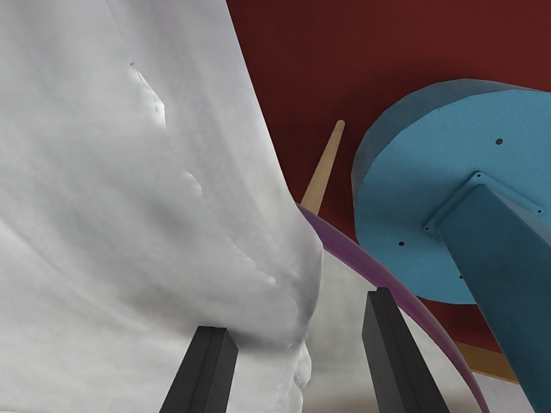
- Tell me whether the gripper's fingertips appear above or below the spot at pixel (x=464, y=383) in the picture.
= above
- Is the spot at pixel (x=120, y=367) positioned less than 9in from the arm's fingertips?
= yes
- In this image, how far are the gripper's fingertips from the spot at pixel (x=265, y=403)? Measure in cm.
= 7.2
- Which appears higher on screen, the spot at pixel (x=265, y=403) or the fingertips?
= the fingertips
